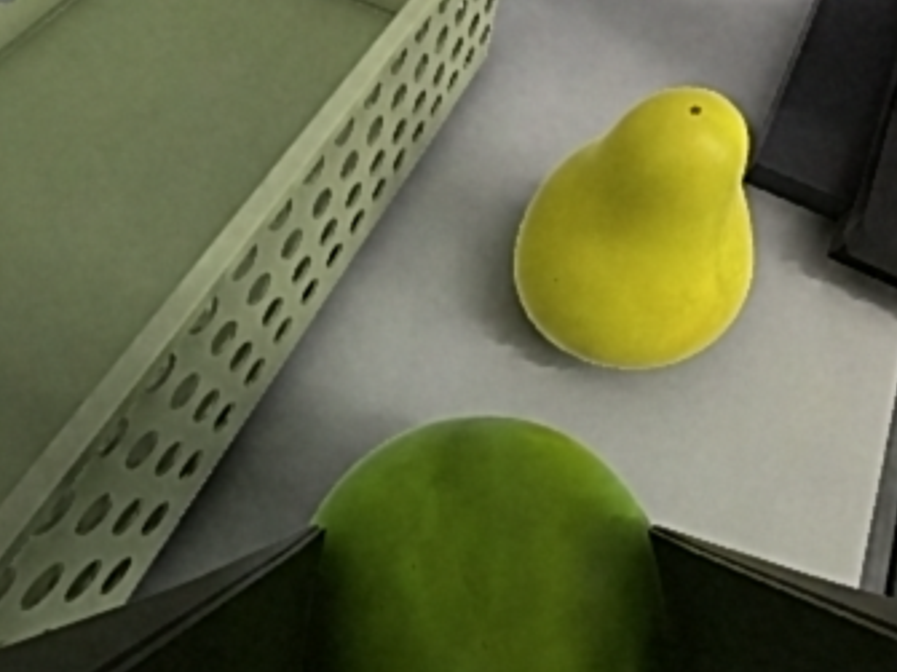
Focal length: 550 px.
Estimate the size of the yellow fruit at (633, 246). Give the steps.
Physical size ≈ 7.4 cm
Endpoints: (633, 107), (633, 369)
Apparent size = 369 − 107 = 262 px
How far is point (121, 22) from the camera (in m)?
0.255
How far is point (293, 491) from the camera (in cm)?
17.1
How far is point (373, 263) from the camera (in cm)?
20.7
